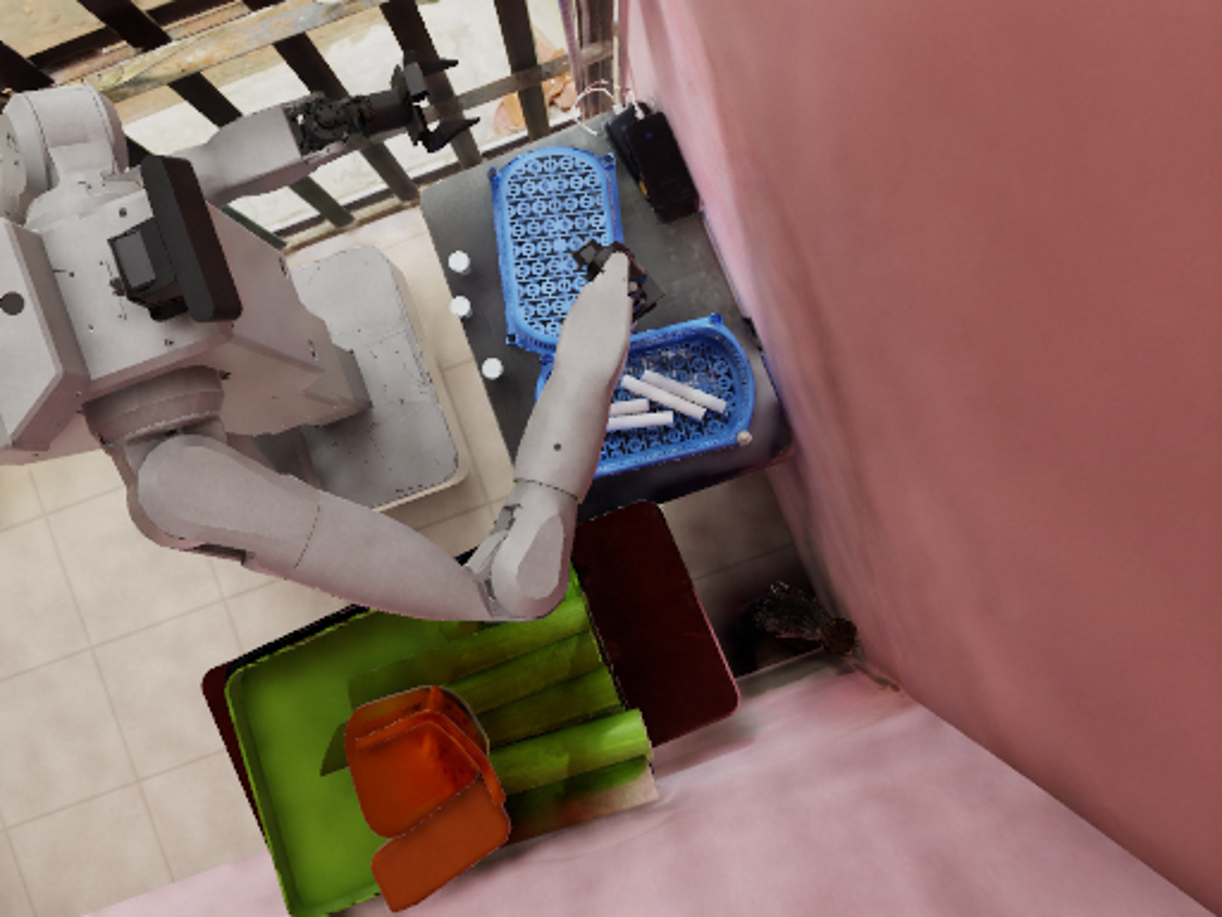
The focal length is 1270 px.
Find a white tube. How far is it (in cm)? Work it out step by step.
Position in the image: (698, 409)
Opposite edges: (623, 380), (703, 414)
Apparent size = √((703 - 623)² + (414 - 380)²) = 87 px
Actual size ≈ 13.8 cm
Depth = focal length × actual size / apparent size = 1270 × 13.8 / 87 = 201.4 cm
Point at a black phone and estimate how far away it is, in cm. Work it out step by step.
Position in the image: (659, 146)
Opposite edges: (640, 117), (683, 219)
Apparent size = √((683 - 640)² + (219 - 117)²) = 111 px
Actual size ≈ 18.0 cm
Depth = focal length × actual size / apparent size = 1270 × 18.0 / 111 = 205.9 cm
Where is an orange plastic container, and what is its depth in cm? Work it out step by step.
Position in the image: (426, 822)
Opposite edges: (396, 695), (452, 880)
Apparent size = √((452 - 396)² + (880 - 695)²) = 193 px
Actual size ≈ 27.7 cm
Depth = focal length × actual size / apparent size = 1270 × 27.7 / 193 = 182.3 cm
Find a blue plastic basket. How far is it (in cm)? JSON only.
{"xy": [738, 416], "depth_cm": 200.7}
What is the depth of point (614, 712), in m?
1.922
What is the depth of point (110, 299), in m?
1.335
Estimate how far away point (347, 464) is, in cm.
249.4
